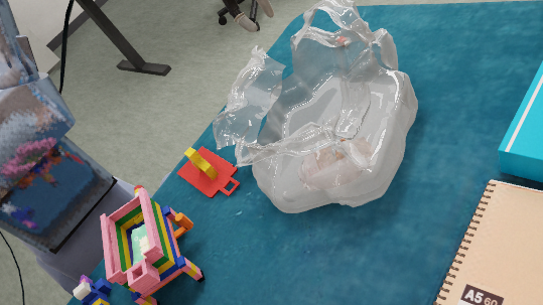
**What's the camera's distance to the plastic bag at (308, 150) (centimeters)? Roughly is fine. Just the number.**
54

**Depth reading at the red slab at (206, 165) (centimeters)? Roughly is fine. Just the number.**
77

**Judge whether the point at (275, 243) lies more than 30 cm away from the camera.**
Yes.

**If I'm looking through this camera, how far away is the point at (20, 160) (centimeters)? Roughly is fine. Just the number.**
74

**How far back from the lens is the point at (372, 301) (centimeters)? Roughly is fine. Just the number.**
52

**Which is at less depth: the point at (161, 233) or the point at (64, 162)?**
point at (161, 233)

